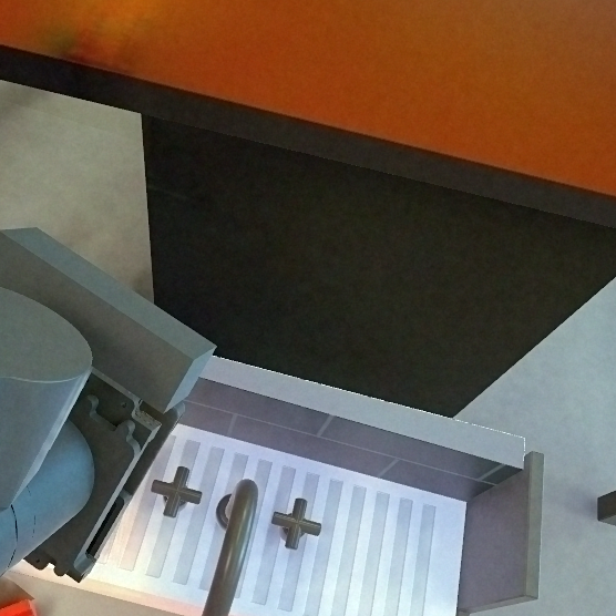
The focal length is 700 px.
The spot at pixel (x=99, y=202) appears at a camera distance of 1221 mm.
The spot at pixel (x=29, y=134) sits 1258 mm from the camera.
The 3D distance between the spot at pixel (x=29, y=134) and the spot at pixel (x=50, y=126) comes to 40 mm.
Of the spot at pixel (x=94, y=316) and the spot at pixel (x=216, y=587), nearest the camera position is the spot at pixel (x=94, y=316).
